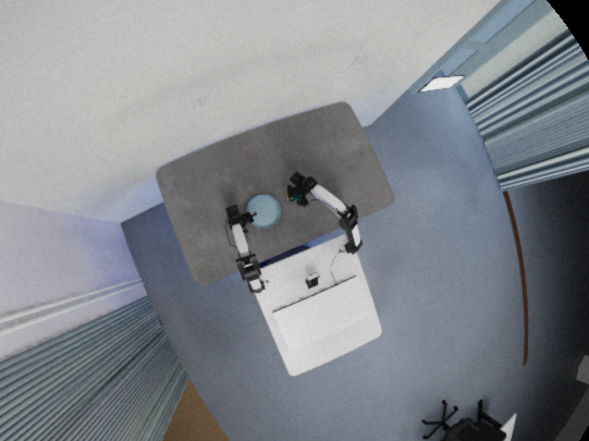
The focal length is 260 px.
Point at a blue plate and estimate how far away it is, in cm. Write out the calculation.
Position in the image: (266, 209)
Edges: (256, 196), (271, 226)
Apparent span = sqrt((271 - 256)**2 + (226 - 196)**2) = 34 px
True span ~ 19.4 cm
Distance = focal length * true span / apparent span = 260 * 19.4 / 34 = 148.4 cm
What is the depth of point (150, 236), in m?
2.173
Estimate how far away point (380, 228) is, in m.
2.292
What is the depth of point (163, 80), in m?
0.746
